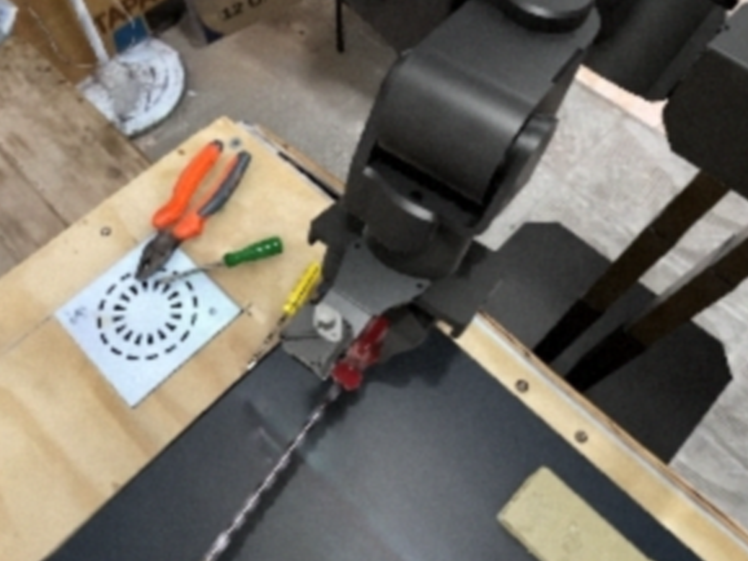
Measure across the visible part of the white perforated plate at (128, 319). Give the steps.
Actual size ≈ 14.4 cm
Opposite edges: (93, 361), (193, 274)
Size in pixels = sqrt((193 - 93)^2 + (361 - 274)^2) = 133 px
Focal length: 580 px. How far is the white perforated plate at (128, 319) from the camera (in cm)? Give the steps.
Distance from the camera = focal length * actual size / size in pixels = 580 * 14.4 / 133 = 62.8 cm
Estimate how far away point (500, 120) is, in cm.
23.4
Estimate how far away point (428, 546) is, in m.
0.393
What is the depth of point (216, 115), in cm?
201.4
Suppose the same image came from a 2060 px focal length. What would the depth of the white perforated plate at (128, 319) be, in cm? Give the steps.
Distance from the camera = focal length * actual size / size in pixels = 2060 * 14.4 / 133 = 223.0 cm
